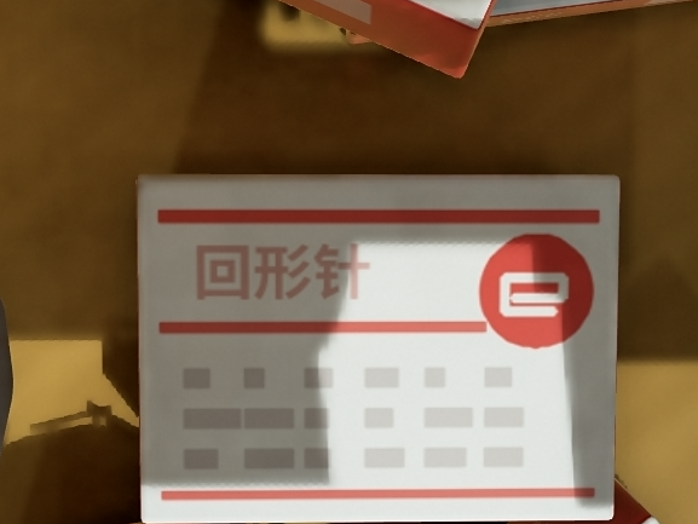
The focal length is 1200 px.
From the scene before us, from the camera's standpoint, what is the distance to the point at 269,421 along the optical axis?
13.0 cm

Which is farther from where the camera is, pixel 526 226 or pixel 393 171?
pixel 393 171

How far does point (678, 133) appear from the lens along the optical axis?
0.518 ft

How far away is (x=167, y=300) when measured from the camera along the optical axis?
129 millimetres

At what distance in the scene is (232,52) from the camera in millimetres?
156

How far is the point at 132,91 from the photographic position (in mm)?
155

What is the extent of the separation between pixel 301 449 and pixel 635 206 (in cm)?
5.8

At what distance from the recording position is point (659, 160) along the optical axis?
158mm

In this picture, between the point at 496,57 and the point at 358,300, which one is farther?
the point at 496,57

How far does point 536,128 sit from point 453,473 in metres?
0.050

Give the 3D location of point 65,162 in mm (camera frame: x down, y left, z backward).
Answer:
(-13, 37, -156)

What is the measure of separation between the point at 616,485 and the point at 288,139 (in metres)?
0.060

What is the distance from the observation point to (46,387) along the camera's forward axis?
0.158 metres

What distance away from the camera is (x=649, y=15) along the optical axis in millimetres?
157

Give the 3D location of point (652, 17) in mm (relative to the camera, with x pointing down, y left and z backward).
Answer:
(-32, -40, -157)

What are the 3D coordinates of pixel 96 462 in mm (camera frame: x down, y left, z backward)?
(27, 33, -159)

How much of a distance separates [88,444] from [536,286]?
65mm

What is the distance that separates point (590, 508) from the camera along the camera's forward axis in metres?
0.132

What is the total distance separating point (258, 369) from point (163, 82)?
46mm
